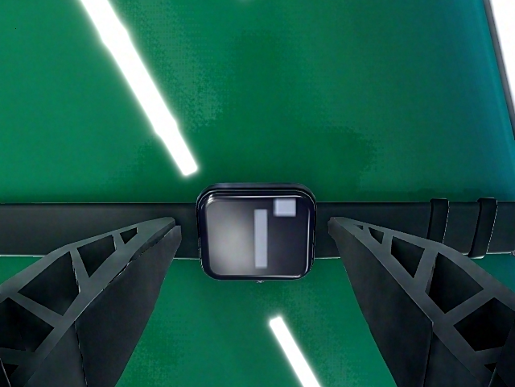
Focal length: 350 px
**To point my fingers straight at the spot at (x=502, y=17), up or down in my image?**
up

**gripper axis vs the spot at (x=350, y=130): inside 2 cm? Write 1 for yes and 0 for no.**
0

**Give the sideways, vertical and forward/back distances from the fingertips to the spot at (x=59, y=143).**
left 6.8 cm, up 2.9 cm, forward 0.8 cm

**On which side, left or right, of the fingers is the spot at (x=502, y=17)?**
right

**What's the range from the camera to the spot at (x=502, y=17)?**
10.6 cm

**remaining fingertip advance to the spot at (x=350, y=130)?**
0.8 cm

